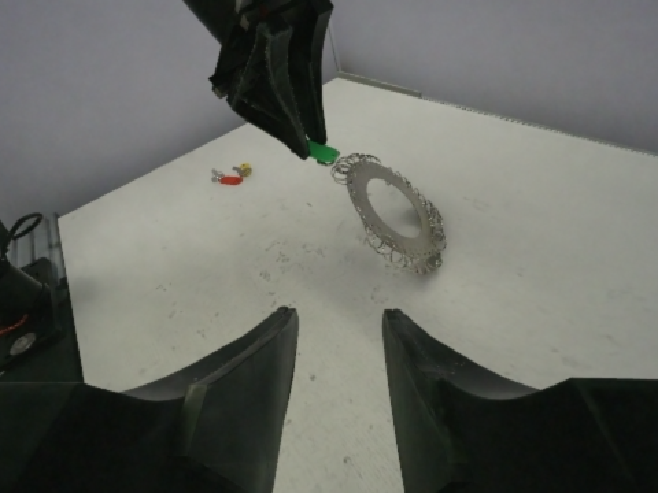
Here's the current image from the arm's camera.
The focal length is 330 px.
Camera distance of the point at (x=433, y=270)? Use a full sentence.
The estimated depth of the point at (x=433, y=270) from the camera is 0.37 m.
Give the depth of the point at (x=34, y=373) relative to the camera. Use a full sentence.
From where the picture was taken, the point at (x=34, y=373) is about 0.42 m away.
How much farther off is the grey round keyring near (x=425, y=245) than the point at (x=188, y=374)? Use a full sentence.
The depth of the grey round keyring near (x=425, y=245) minus the depth of the point at (x=188, y=374) comes out to 0.30 m.
